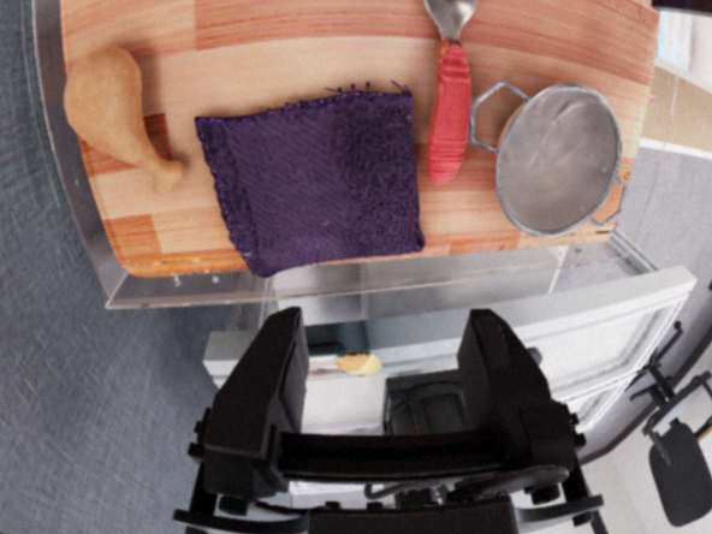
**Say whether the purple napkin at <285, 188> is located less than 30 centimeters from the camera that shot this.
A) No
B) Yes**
B

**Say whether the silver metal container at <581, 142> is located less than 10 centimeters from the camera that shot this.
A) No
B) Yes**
A

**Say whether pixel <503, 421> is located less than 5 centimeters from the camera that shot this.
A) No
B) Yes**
A

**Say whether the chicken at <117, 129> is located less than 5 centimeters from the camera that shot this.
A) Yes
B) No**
B

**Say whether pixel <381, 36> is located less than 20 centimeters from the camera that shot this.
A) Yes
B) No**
A

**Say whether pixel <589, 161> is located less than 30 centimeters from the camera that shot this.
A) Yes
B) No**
A

